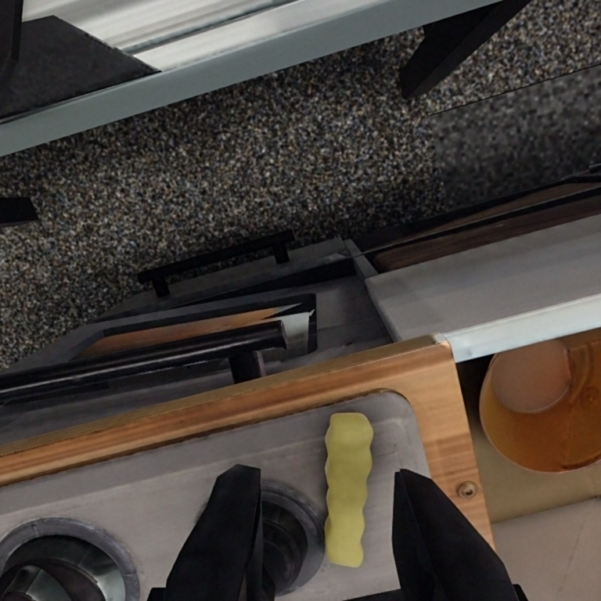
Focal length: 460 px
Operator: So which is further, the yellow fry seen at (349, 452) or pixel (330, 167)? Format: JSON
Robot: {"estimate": "pixel (330, 167)"}
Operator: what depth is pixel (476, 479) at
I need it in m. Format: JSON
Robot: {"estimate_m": 0.178}
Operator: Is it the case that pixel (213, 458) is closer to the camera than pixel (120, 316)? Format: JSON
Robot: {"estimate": true}
